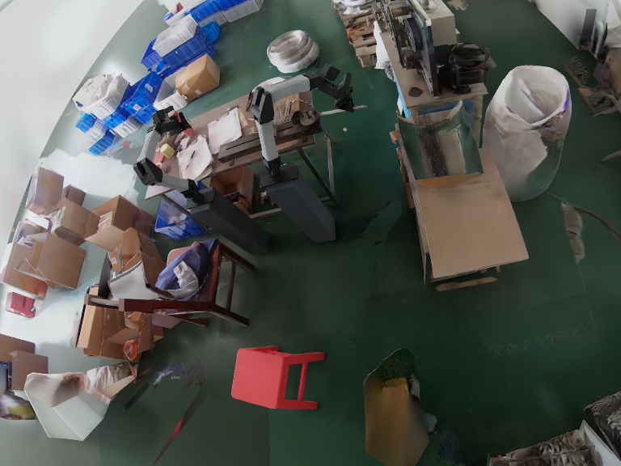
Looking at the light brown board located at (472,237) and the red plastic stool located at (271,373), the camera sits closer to the light brown board.
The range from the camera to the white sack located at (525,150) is 1.30 m.
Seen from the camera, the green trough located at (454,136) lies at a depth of 1.30 m.
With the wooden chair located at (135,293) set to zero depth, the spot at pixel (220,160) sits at 0.35 m.
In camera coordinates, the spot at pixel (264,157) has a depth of 1.34 m.
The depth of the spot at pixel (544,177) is 1.36 m.
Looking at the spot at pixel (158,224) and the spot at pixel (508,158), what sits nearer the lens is the spot at pixel (508,158).
